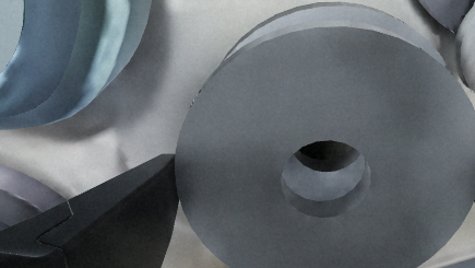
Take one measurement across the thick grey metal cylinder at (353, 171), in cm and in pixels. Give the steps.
True span ~ 7.3 cm
Edges: (197, 93), (460, 225)
Span in the image = sqrt((460 - 197)**2 + (225 - 93)**2) = 294 px
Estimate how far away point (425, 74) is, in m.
0.093
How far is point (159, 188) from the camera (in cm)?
9.3
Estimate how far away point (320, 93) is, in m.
0.095
